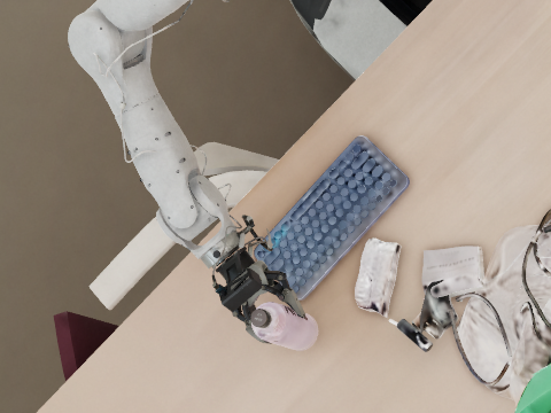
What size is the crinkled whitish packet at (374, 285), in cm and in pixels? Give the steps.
Physical span ≈ 11.6 cm
Edges: (369, 310), (384, 242)
Span in pixels = sqrt((384 - 369)^2 + (310 - 242)^2) = 70 px
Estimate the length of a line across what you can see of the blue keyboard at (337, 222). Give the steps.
Physical span ≈ 12.9 cm
Edges: (305, 193), (358, 241)
Span in pixels = sqrt((358 - 305)^2 + (241 - 193)^2) = 72 px
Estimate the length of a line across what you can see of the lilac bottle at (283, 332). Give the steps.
Physical span ≈ 6.1 cm
Edges: (279, 345), (291, 309)
Span in pixels = sqrt((291 - 279)^2 + (345 - 309)^2) = 38 px
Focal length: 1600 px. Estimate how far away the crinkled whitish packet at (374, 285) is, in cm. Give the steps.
Distance = focal length * physical span / span in pixels = 1600 * 11.6 / 70 = 265.1 cm
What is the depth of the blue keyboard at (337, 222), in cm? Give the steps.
Distance = focal length * physical span / span in pixels = 1600 * 12.9 / 72 = 286.7 cm
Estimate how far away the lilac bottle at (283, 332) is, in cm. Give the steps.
Distance = focal length * physical span / span in pixels = 1600 * 6.1 / 38 = 256.8 cm
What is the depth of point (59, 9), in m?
4.026
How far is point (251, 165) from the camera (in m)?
2.901
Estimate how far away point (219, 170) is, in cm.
293.2
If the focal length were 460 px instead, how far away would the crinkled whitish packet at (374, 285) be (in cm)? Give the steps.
Distance = focal length * physical span / span in pixels = 460 * 11.6 / 70 = 76.2 cm
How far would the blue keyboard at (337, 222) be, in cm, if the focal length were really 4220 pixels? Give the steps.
Distance = focal length * physical span / span in pixels = 4220 * 12.9 / 72 = 756.1 cm
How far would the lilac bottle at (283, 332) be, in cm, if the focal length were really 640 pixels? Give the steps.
Distance = focal length * physical span / span in pixels = 640 * 6.1 / 38 = 102.7 cm
